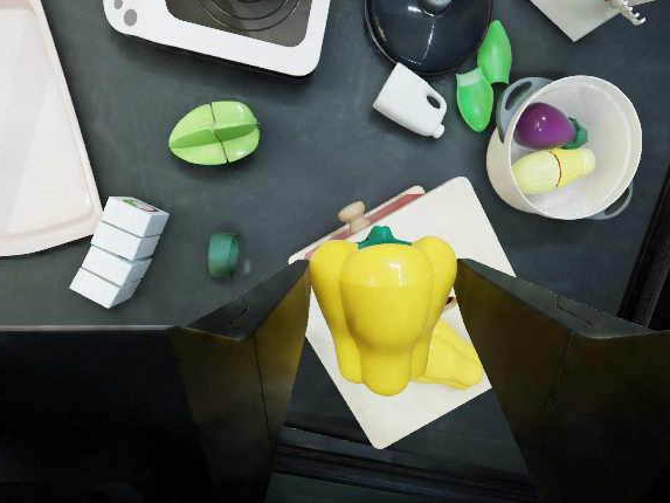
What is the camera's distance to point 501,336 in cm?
8.1

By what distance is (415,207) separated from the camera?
22.5 cm

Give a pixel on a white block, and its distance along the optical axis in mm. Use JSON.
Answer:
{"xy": [117, 240], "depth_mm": 291}

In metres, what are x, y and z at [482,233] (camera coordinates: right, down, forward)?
(0.102, -0.013, 0.229)

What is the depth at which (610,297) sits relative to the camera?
0.357 m

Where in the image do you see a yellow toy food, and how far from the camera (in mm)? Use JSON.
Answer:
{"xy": [572, 159], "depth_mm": 295}

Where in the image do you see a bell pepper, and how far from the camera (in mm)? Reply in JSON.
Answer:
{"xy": [373, 329], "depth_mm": 98}

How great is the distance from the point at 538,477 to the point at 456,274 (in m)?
0.055

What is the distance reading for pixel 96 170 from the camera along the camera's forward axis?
318 millimetres

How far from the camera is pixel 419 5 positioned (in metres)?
0.291

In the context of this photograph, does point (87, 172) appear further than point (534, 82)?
Yes

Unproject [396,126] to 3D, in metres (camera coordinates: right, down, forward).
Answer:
(0.061, -0.121, 0.323)

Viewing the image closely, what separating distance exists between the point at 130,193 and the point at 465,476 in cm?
46.7

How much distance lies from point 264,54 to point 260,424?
29.2 centimetres

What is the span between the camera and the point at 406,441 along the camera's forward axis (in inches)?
14.61

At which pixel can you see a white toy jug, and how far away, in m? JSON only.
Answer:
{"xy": [405, 92], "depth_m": 0.292}

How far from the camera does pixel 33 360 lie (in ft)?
0.130

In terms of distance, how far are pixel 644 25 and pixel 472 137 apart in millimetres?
198

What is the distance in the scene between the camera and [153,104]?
312mm

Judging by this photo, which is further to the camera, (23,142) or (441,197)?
(23,142)

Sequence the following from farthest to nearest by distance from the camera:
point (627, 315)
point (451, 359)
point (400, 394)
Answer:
point (627, 315) > point (400, 394) > point (451, 359)
